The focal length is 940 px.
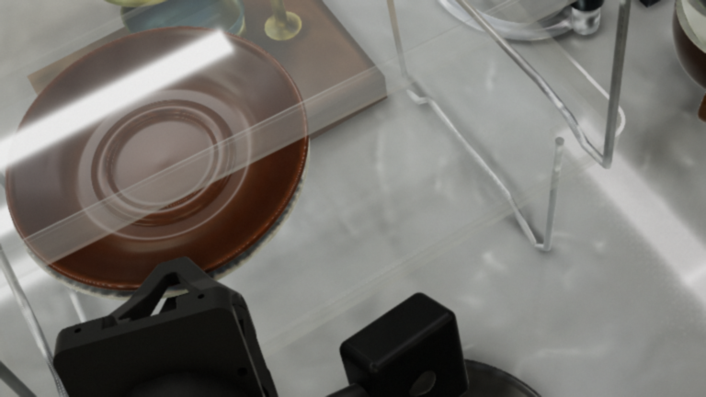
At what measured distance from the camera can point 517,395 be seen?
537 millimetres

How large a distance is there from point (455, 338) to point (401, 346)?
0.98 inches

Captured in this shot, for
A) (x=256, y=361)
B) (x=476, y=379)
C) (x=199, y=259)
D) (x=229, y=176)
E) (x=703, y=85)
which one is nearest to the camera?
(x=256, y=361)

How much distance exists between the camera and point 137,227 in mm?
460

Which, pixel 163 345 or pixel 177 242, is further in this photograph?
pixel 177 242

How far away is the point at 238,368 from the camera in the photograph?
341 millimetres

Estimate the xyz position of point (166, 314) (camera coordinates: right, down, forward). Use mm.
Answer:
(-65, 41, 328)

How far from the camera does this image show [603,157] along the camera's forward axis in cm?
46.0

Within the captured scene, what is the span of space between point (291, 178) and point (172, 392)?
0.484ft

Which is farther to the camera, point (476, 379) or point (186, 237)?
point (476, 379)

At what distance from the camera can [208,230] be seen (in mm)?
453

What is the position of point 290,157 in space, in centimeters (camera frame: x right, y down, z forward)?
(-3.1, -2.0, 45.8)

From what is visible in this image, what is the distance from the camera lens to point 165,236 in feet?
1.50

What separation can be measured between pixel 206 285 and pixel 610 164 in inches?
8.23

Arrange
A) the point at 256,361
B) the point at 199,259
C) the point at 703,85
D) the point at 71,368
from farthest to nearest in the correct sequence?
the point at 703,85
the point at 199,259
the point at 256,361
the point at 71,368

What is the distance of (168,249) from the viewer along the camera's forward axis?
0.45m

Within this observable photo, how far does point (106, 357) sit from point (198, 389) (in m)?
0.03

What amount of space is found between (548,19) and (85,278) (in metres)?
0.41

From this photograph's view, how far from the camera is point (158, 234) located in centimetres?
45.7

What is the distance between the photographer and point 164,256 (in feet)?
1.46

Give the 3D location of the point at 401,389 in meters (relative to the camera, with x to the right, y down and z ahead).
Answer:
(0.018, 0.069, 0.339)

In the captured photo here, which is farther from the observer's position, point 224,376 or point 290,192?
point 290,192

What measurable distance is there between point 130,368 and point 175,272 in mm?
90
